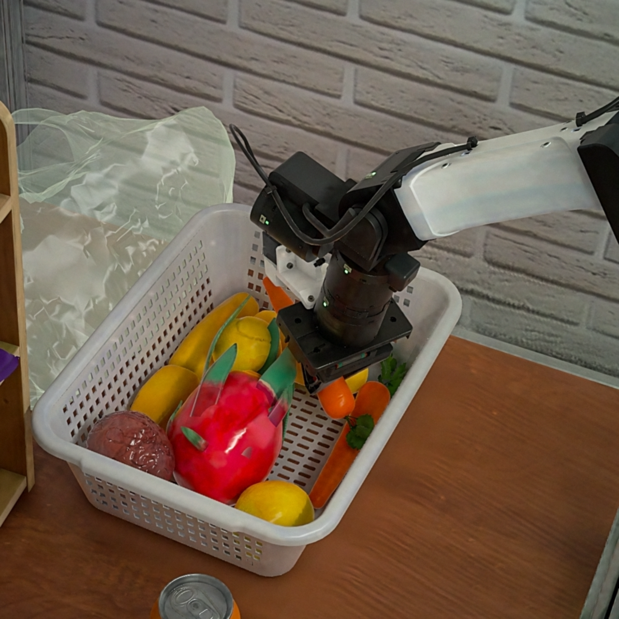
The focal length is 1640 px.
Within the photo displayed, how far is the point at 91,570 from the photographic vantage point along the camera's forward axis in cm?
133.6

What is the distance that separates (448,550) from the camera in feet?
4.526

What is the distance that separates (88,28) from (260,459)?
495 millimetres

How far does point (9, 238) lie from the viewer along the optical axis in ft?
3.949

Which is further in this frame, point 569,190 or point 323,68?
point 323,68

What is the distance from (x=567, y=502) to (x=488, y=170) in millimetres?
396

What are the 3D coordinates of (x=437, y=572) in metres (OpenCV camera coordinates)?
(0.106, 0.219, 1.361)

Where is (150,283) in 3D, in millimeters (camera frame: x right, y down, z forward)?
(-140, -23, 1441)

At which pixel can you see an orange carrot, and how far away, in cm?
(336, 400), 142.6 cm

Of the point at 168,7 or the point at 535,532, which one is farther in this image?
the point at 168,7

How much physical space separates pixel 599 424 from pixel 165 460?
419 millimetres

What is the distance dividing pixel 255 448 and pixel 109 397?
147mm

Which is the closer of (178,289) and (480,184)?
(480,184)

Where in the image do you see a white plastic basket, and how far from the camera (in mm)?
(228, 261), 1545 mm

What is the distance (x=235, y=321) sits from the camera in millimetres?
1453

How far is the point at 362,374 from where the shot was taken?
1.479 meters

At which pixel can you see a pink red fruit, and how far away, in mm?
(242,412), 1348 mm

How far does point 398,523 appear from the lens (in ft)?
4.582

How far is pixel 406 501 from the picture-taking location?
1.416 metres

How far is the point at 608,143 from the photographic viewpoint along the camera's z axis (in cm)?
105.2
